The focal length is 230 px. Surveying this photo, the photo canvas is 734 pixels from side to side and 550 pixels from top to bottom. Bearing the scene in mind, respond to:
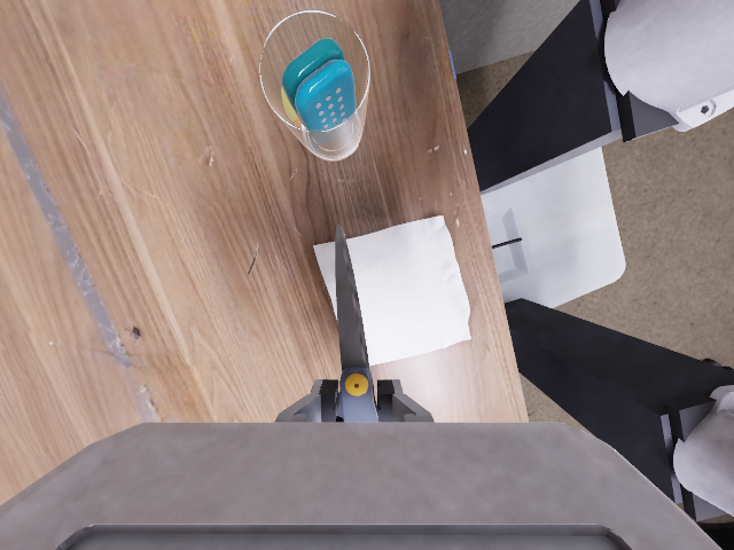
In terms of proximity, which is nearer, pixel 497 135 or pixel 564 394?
pixel 497 135

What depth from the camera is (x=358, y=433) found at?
9.2cm

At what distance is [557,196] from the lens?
71.5cm

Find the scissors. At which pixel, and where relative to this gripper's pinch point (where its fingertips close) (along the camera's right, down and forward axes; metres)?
(359, 399), offset (0.001, 0.002, -0.010)

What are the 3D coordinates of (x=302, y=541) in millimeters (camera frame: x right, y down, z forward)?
(-17, 70, 61)

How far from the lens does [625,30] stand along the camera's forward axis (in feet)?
0.719

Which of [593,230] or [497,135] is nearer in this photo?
[497,135]

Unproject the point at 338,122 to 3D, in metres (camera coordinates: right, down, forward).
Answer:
(-0.026, -0.140, 0.210)

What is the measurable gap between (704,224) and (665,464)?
153.1 cm

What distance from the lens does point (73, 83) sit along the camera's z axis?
0.799 feet

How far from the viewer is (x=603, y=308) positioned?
1159mm

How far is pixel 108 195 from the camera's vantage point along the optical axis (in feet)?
0.849

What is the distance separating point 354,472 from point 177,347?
309mm

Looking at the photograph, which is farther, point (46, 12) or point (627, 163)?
point (627, 163)

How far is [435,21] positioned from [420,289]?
0.279m

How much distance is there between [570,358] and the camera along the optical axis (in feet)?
1.451

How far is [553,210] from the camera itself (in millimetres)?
721

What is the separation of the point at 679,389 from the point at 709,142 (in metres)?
1.546
